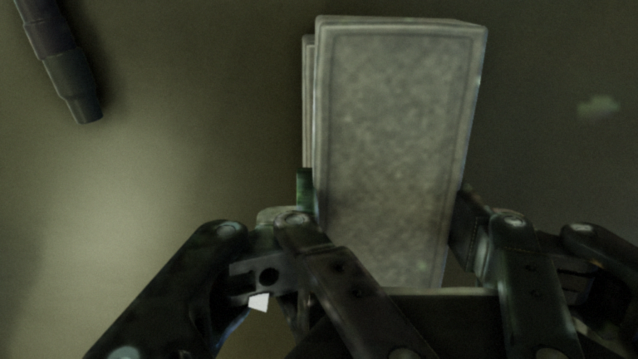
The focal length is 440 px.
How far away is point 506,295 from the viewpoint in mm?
90

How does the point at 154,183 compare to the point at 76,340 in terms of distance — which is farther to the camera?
the point at 76,340

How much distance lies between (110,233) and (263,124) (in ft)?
0.354

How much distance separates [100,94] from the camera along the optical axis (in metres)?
0.211

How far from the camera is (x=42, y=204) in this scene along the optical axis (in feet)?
0.763

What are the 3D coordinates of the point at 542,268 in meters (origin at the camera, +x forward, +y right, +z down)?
(0.098, 0.051, 0.020)

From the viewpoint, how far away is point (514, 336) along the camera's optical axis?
7.9cm

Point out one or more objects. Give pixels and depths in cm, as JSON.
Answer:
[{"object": "black marker", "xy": [45, 32], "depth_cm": 18.2}]

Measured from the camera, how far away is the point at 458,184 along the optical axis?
0.148m

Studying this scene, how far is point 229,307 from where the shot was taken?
0.119 meters

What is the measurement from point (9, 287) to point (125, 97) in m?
0.140

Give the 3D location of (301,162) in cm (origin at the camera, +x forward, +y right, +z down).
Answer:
(23.6, -1.0, -0.9)

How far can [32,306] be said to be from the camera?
260 mm

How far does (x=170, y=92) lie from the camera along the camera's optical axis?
0.700 ft

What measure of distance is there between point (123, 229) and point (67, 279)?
0.049m

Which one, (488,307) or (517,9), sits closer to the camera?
(488,307)

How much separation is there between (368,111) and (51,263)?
8.41 inches

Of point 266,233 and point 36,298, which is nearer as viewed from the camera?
point 266,233
